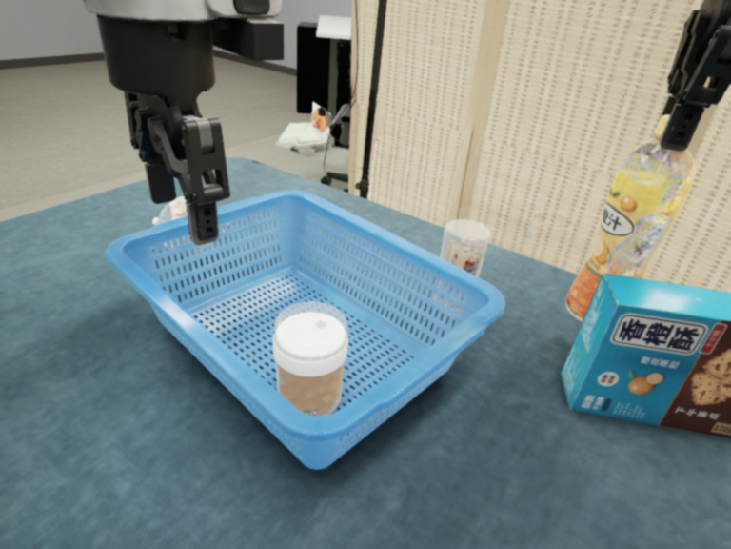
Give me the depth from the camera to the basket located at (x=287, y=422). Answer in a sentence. The depth is 32.6 centimetres.
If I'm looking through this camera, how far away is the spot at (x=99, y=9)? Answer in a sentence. The camera is 30.4 centimetres from the spot at (x=99, y=9).
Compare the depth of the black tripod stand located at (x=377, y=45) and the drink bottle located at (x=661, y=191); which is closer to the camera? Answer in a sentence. It looks like the drink bottle is nearer.
